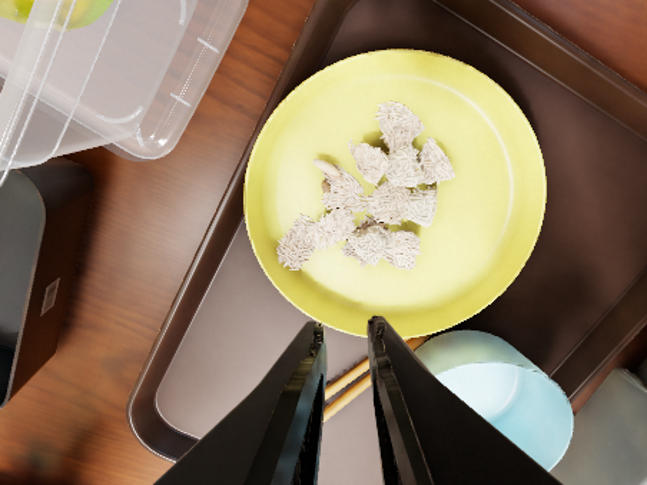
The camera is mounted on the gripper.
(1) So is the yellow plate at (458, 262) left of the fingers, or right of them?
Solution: Right.
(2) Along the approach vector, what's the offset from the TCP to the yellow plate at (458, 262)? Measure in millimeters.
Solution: Around 120 millimetres.
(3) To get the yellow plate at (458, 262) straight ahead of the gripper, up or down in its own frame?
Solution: Down.
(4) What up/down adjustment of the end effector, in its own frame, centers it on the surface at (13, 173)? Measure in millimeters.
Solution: Up by 9 millimetres.
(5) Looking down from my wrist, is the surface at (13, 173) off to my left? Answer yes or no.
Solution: Yes.
